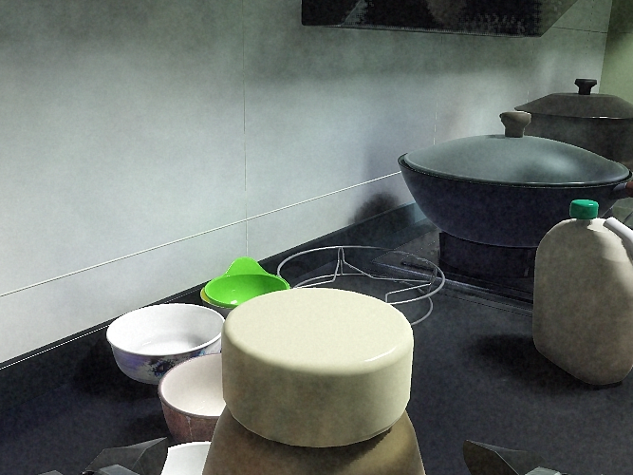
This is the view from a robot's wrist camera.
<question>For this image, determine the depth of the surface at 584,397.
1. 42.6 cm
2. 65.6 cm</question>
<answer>2</answer>
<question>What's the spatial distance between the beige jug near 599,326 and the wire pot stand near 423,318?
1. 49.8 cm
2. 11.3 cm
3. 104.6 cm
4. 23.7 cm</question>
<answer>4</answer>
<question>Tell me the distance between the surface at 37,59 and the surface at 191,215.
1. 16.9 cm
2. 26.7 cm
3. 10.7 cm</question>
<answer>2</answer>
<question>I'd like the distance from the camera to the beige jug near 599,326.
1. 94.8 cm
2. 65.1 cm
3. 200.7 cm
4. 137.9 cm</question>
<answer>2</answer>
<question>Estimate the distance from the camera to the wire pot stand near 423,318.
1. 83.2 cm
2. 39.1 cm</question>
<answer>1</answer>
